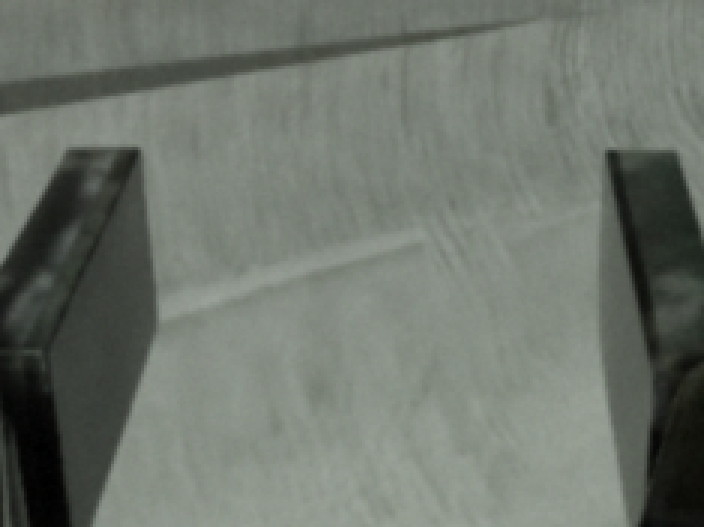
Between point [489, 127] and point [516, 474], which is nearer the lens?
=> Pretty sure it's point [516, 474].
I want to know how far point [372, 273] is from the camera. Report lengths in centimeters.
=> Around 31.1 centimeters.
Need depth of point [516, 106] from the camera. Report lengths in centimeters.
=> It's 33.2 centimeters away.
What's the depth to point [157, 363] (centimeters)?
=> I'd estimate 29.1 centimeters.
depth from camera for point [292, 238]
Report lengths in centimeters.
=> Somewhere near 31.0 centimeters.
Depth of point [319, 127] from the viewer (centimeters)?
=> The depth is 31.3 centimeters.
